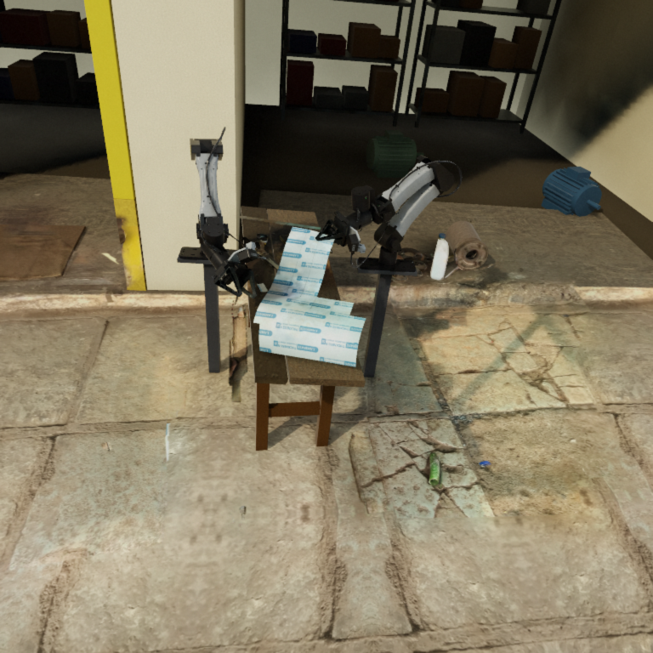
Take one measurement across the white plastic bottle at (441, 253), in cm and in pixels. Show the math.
Real span ≈ 19.5 cm
Opposite edges: (436, 278), (445, 239)
Span in pixels = √((445 − 436)² + (278 − 239)²) = 40 px
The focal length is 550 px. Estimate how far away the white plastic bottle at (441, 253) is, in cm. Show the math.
Distance = focal length × real span ÷ span in pixels = 550 × 19.5 ÷ 40 = 268.1 cm
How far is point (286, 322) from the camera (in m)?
1.469
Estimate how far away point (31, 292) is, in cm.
240.8
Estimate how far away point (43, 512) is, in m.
1.631
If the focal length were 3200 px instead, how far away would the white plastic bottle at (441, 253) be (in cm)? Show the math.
Distance = focal length × real span ÷ span in pixels = 3200 × 19.5 ÷ 40 = 1560.0 cm
